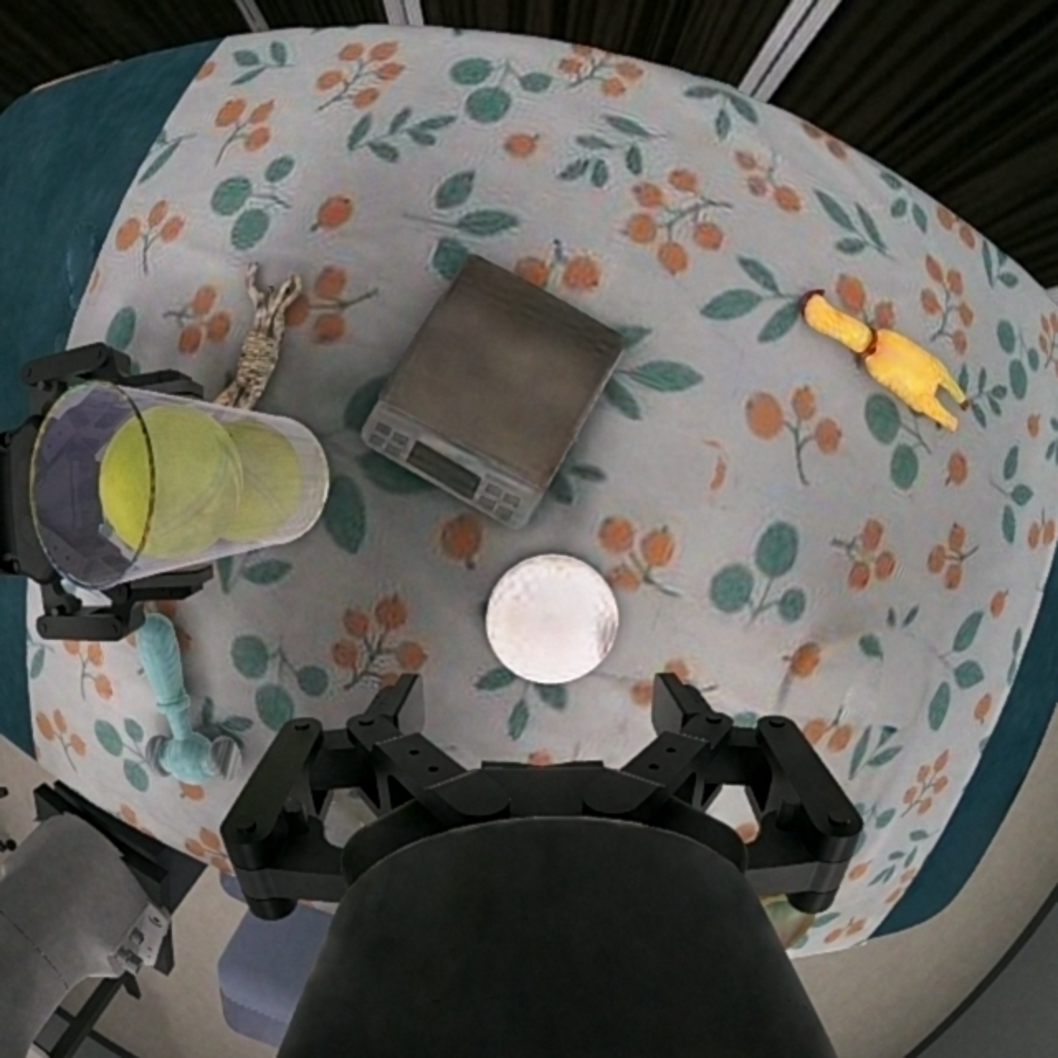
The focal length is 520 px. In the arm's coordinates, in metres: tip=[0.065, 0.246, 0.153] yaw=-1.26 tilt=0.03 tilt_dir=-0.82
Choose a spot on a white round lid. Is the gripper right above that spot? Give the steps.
White round lid: pixel (567, 612)
Spot straight below the gripper: (530, 618)
Error right in the picture ≈ 0.021 m
Error up in the picture ≈ 0.004 m
Picture right, in the arm's axes = (cos(yaw), sin(yaw)) = (cos(-1.26), sin(-1.26)) = (0.306, -0.952)
Picture up, in the arm's axes = (-sin(yaw), cos(yaw)) = (0.952, 0.306)
Move = error right × picture right + error up × picture up = 0.021 × (0.306, -0.952) + 0.004 × (0.952, 0.306) = (0.010, -0.019) m
New position = tip + move = (0.065, 0.246) + (0.010, -0.019) = (0.075, 0.227) m
Distance to move = √(0.010² + (-0.019)²) = 0.021 m
Lined up (within 0.02 m)? 0.021 ≥ 0.02, so no
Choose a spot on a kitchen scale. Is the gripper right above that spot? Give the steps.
Kitchen scale: pixel (458, 407)
Spot straight below the gripper: (530, 618)
Error right in the picture ≈ -0.039 m
Error up in the picture ≈ 0.118 m
Picture right, in the arm's axes = (cos(yaw), sin(yaw)) = (cos(-1.26), sin(-1.26)) = (0.306, -0.952)
Picture up, in the arm's axes = (-sin(yaw), cos(yaw)) = (0.952, 0.306)
Move = error right × picture right + error up × picture up = -0.039 × (0.306, -0.952) + 0.118 × (0.952, 0.306) = (0.100, 0.073) m
New position = tip + move = (0.065, 0.246) + (0.100, 0.073) = (0.165, 0.319) m
Distance to move = √(0.100² + 0.073²) = 0.124 m
Lined up (within 0.02 m)? 0.124 ≥ 0.02, so no
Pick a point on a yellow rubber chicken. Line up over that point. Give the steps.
Yellow rubber chicken: pixel (913, 376)
Spot straight below the gripper: (530, 618)
Error right in the picture ≈ 0.247 m
Error up in the picture ≈ 0.152 m
Picture right, in the arm's axes = (cos(yaw), sin(yaw)) = (cos(-1.26), sin(-1.26)) = (0.306, -0.952)
Picture up, in the arm's axes = (-sin(yaw), cos(yaw)) = (0.952, 0.306)
Move = error right × picture right + error up × picture up = 0.247 × (0.306, -0.952) + 0.152 × (0.952, 0.306) = (0.220, -0.189) m
New position = tip + move = (0.065, 0.246) + (0.220, -0.189) = (0.285, 0.057) m
Distance to move = √(0.220² + (-0.189)²) = 0.290 m
Already lined up (within 0.02 m)? 0.290 ≥ 0.02, so no
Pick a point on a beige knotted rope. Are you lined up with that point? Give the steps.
Beige knotted rope: pixel (248, 366)
Spot straight below the gripper: (530, 618)
Error right in the picture ≈ -0.169 m
Error up in the picture ≈ 0.151 m
Picture right, in the arm's axes = (cos(yaw), sin(yaw)) = (cos(-1.26), sin(-1.26)) = (0.306, -0.952)
Picture up, in the arm's axes = (-sin(yaw), cos(yaw)) = (0.952, 0.306)
Move = error right × picture right + error up × picture up = -0.169 × (0.306, -0.952) + 0.151 × (0.952, 0.306) = (0.092, 0.207) m
New position = tip + move = (0.065, 0.246) + (0.092, 0.207) = (0.157, 0.453) m
Distance to move = √(0.092² + 0.207²) = 0.227 m
Lined up (within 0.02 m)? 0.227 ≥ 0.02, so no
